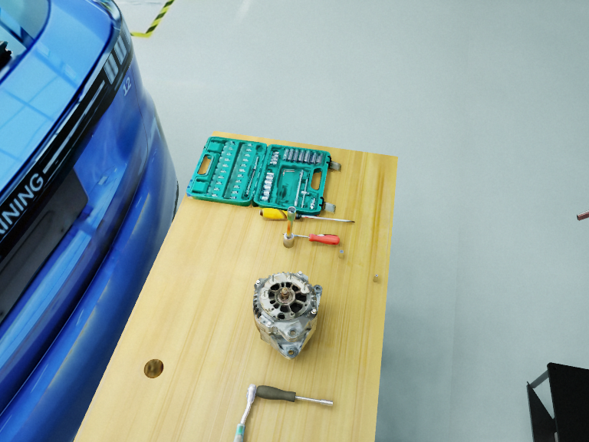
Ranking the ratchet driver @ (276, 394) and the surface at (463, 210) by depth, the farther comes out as the surface at (463, 210).
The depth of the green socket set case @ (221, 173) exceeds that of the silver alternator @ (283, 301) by 38 centimetres.
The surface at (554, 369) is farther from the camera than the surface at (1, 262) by 64 centimetres.
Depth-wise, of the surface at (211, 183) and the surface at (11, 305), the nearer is the surface at (11, 305).
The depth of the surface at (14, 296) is 99 centimetres.
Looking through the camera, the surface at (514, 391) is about 184 centimetres away.
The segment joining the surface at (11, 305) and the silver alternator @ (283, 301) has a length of 58 centimetres.
